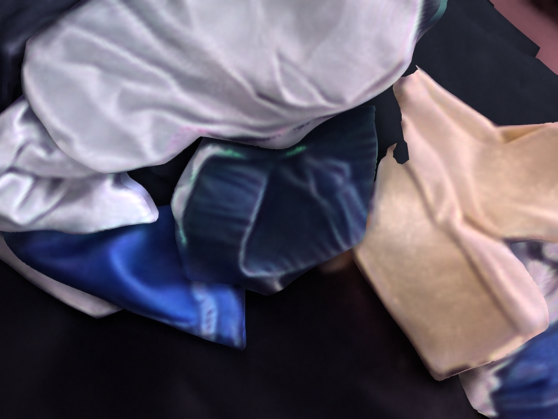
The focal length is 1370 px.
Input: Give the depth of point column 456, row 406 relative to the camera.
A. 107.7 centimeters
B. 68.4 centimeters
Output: B.
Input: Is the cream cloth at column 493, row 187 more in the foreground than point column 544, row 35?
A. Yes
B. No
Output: A.
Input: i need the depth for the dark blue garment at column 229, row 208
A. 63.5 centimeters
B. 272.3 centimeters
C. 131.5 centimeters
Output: A.
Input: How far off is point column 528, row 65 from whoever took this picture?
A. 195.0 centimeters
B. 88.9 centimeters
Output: B.
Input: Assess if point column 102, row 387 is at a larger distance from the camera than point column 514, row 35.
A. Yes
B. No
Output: B.
